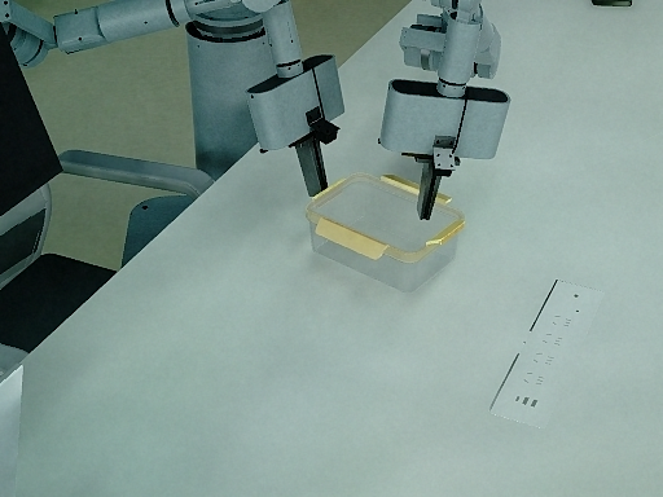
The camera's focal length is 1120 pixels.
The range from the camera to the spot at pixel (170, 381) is 137 cm.
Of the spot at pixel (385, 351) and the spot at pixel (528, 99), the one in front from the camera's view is the spot at pixel (385, 351).
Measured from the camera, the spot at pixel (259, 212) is 168 cm away.
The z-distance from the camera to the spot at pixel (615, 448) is 126 cm.
